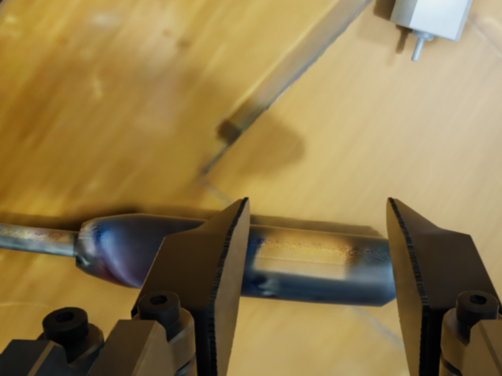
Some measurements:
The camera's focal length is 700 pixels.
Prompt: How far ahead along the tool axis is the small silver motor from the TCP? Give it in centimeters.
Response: 3.2 cm

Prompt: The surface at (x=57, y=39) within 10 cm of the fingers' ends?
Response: Yep

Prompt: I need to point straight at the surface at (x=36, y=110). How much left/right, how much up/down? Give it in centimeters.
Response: Left: 7.8 cm, up: 1.6 cm

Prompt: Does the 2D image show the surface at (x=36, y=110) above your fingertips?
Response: Yep

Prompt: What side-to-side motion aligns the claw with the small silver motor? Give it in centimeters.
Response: Right: 3.4 cm

